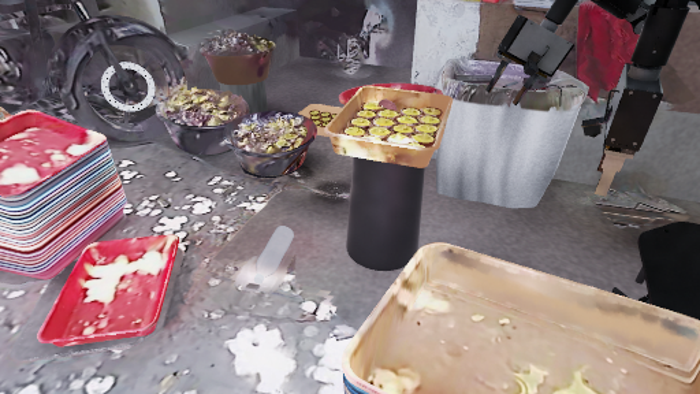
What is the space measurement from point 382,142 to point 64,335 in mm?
1075

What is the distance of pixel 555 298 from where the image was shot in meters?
0.65

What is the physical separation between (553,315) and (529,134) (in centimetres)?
103.3

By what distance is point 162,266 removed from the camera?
1.44m

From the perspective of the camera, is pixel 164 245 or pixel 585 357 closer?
pixel 585 357

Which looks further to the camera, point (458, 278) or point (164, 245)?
point (164, 245)

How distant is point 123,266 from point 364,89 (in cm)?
104.7

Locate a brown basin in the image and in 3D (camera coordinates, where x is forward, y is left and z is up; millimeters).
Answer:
(239, 69), at (2298, 617, 716)

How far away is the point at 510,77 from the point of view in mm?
1717

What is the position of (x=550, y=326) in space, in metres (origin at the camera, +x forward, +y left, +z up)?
(0.635, -0.310, -0.200)

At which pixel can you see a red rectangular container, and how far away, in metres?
(130, 305), 1.293 metres

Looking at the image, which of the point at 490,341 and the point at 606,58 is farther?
the point at 606,58

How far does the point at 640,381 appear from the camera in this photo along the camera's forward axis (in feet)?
1.80

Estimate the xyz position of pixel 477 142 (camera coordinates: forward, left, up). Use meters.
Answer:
(1.611, -0.502, 0.212)

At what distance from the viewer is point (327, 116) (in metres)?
2.49

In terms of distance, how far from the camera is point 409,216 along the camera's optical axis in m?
1.33

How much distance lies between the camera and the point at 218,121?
6.596 feet

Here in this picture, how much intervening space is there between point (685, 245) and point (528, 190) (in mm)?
666

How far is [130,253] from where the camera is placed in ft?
4.90

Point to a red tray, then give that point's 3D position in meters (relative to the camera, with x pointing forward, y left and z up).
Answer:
(40, 145), at (1.462, 1.104, 0.183)

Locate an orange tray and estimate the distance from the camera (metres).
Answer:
(376,152), 1.112 metres
